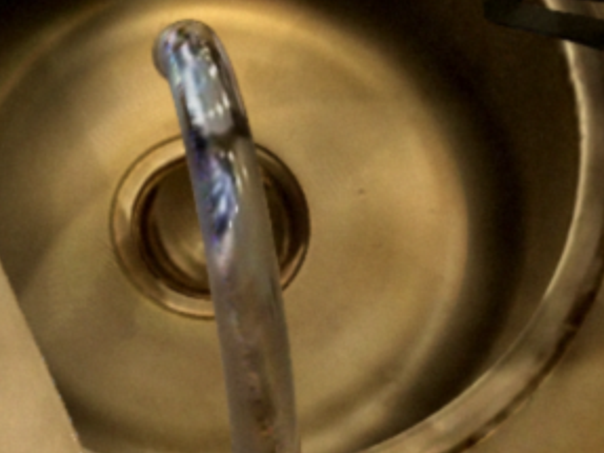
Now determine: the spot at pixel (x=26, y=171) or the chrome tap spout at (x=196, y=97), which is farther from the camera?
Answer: The spot at pixel (x=26, y=171).
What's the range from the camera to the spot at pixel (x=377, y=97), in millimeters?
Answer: Around 1196mm.
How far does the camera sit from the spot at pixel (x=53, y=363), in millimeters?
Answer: Around 1123mm.
